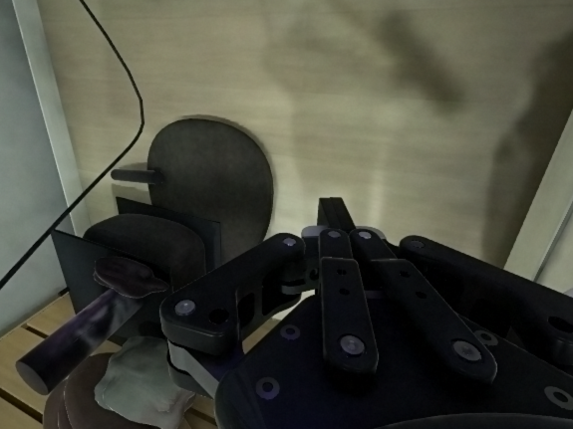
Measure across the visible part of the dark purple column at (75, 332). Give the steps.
Real size ≈ 12.1 cm
Endpoints: (66, 322), (94, 351)
Apparent size = sqrt((94 - 66)^2 + (351 - 322)^2) = 40 px
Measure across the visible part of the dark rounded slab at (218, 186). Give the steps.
Real size ≈ 58.0 cm
Endpoints: (157, 134), (267, 227)
Apparent size = sqrt((267 - 157)^2 + (227 - 134)^2) = 144 px
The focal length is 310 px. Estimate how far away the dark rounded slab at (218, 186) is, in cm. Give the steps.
Distance = focal length * real size / apparent size = 310 * 58.0 / 144 = 124.9 cm
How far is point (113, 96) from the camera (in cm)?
136.1
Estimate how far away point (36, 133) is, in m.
1.432
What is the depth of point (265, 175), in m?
1.144
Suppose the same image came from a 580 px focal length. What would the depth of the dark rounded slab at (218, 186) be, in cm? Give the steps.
Distance = focal length * real size / apparent size = 580 * 58.0 / 144 = 233.6 cm
